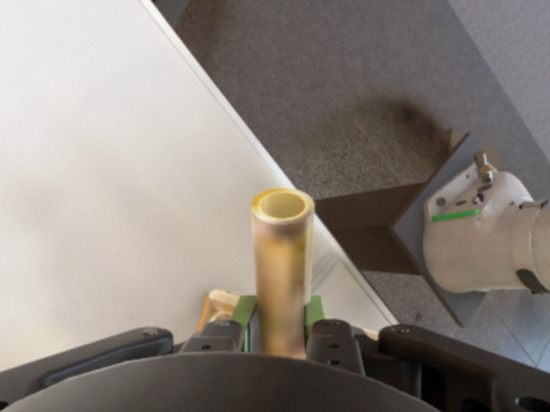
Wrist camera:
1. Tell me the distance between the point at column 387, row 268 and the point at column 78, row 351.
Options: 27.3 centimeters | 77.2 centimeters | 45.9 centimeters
77.2 centimeters
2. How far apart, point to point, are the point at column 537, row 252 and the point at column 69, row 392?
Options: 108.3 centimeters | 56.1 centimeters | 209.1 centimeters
56.1 centimeters
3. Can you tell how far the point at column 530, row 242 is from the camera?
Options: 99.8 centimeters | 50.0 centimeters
50.0 centimeters
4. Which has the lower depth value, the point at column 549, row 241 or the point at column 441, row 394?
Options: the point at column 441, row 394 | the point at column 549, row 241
the point at column 441, row 394
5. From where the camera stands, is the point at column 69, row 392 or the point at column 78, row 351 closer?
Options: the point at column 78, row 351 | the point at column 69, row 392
the point at column 69, row 392
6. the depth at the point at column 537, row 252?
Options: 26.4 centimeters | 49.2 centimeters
49.2 centimeters
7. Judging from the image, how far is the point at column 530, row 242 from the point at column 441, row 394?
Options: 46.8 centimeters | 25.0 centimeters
46.8 centimeters
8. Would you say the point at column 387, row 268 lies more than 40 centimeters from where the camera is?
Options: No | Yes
Yes
